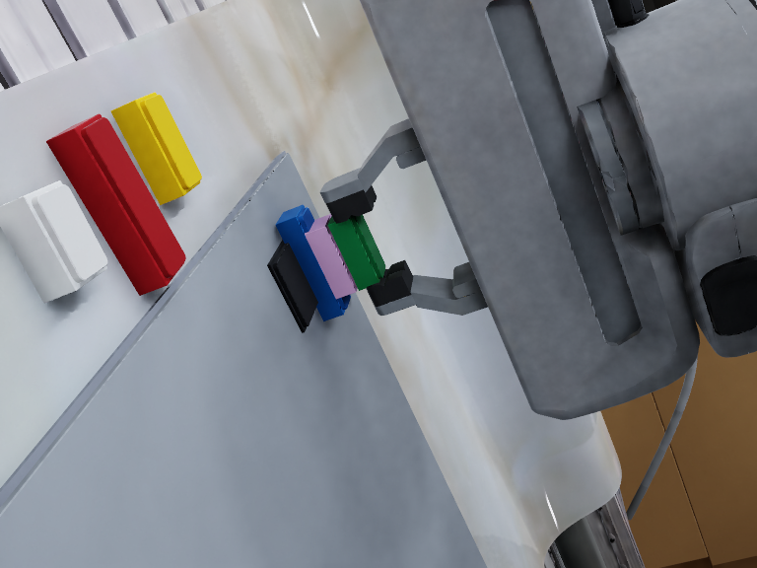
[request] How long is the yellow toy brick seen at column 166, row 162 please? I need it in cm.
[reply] 3.2 centimetres
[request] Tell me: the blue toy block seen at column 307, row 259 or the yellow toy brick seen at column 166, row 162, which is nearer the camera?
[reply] The yellow toy brick
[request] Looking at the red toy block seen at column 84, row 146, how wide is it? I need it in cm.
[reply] 1.8 centimetres
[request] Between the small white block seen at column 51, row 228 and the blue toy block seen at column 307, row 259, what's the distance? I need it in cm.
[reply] 16.0 centimetres
